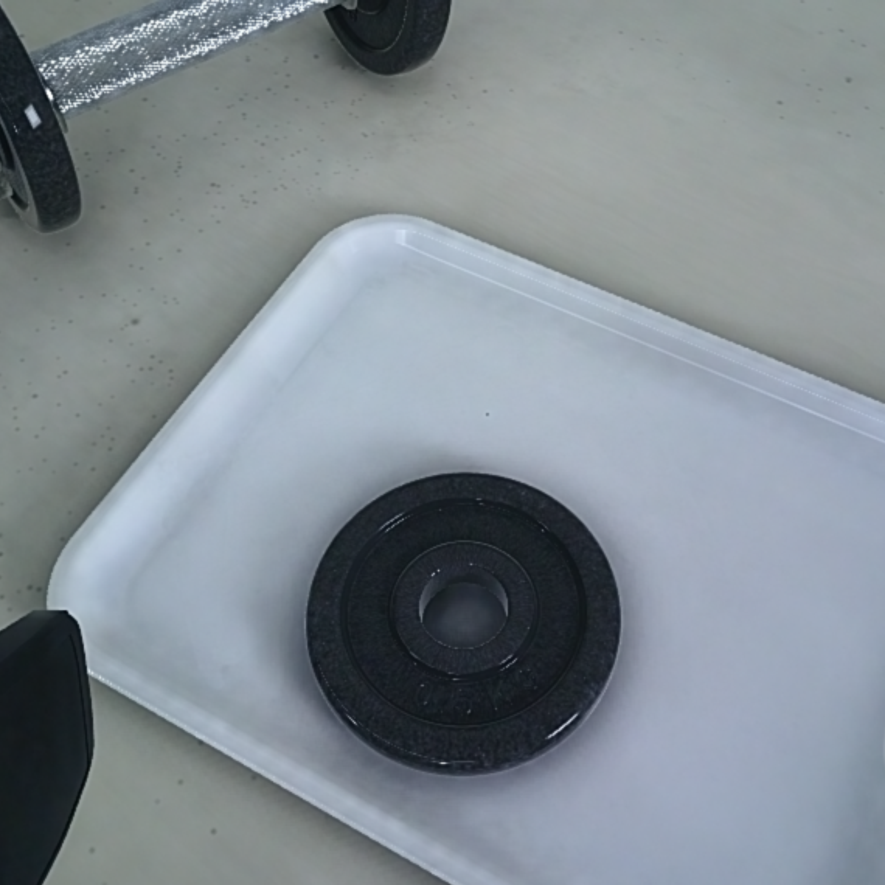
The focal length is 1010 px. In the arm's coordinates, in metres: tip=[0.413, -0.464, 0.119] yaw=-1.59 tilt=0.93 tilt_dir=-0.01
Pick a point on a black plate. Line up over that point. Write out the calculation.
Black plate: pixel (354, 615)
Going straight down, the gripper lands at: (490, 882)
Offset right in the image ≈ -0.040 m
Offset up in the image ≈ 0.071 m
Image right, in the arm's axes = (cos(yaw), sin(yaw)) = (cos(-1.59), sin(-1.59)) = (-0.019, -1.000)
Image up, in the arm's axes = (-sin(yaw), cos(yaw)) = (1.000, -0.019)
Move = offset right × image right + offset up × image up = -0.040 × (-0.019, -1.000) + 0.071 × (1.000, -0.019) = (0.072, 0.039) m
Goal = tip + move = (0.413, -0.464) + (0.072, 0.039) = (0.485, -0.425) m
Length of the move = √(0.072² + 0.039²) = 0.082 m
Already lined up (within 0.02 m)? 0.082 ≥ 0.02, so no
